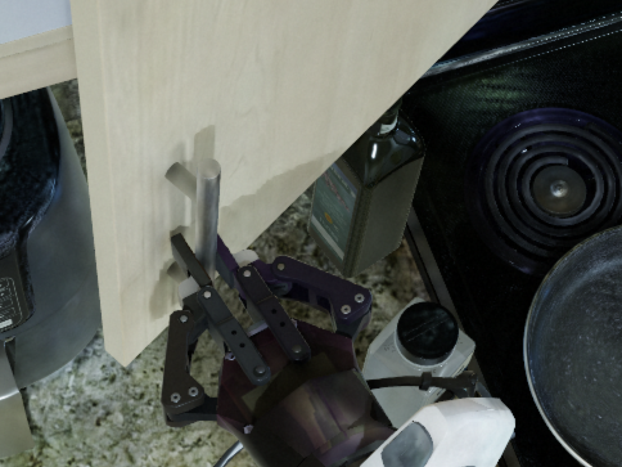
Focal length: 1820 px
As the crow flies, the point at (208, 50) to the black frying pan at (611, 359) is 93 cm.
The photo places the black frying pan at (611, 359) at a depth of 172 cm.
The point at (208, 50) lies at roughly 88 cm from the camera.
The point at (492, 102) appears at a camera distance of 184 cm.
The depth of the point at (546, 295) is 172 cm.
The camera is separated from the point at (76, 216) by 155 cm.
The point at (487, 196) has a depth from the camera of 179 cm.
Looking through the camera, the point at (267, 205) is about 115 cm away.
